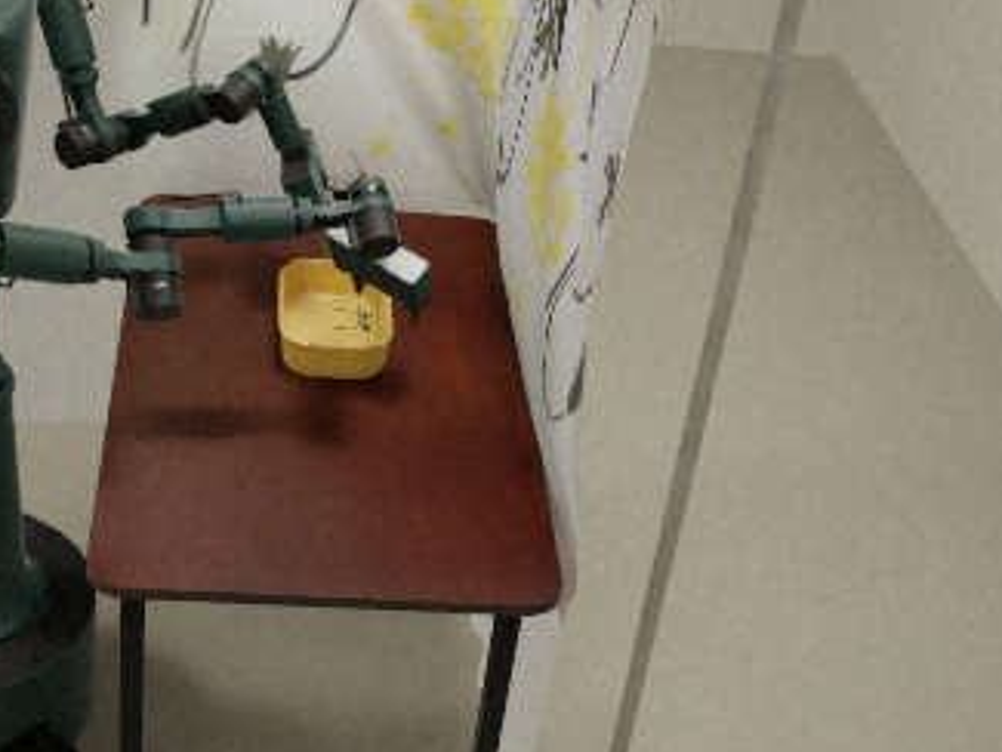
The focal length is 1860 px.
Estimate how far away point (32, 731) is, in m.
2.859
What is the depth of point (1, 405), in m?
2.653
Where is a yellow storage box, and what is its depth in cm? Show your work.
Pixel: (322, 294)
Edge pixels: (281, 316), (391, 322)
Size in pixels = √((391 - 281)² + (322 - 316)²) = 110 px
Physical size ≈ 17.1 cm
Distance = focal length · physical size / size in pixels = 1860 · 17.1 / 110 = 289.1 cm
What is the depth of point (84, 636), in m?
2.895
